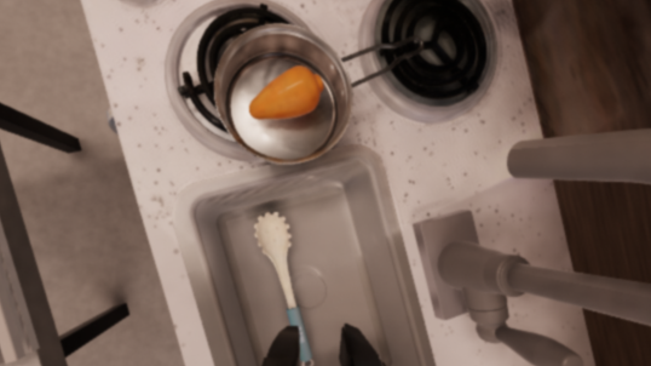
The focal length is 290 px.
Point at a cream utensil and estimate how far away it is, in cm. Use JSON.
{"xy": [268, 227], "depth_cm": 30.6}
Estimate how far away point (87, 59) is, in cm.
76.8
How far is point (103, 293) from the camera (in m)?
0.772
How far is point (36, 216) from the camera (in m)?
0.747
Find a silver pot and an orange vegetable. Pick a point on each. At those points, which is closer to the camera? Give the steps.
Silver pot: at (270, 139), depth ~ 22.4 cm
Orange vegetable: at (305, 85), depth ~ 19.5 cm
Depths: 19.5 < 22.4
Closer to the camera: orange vegetable
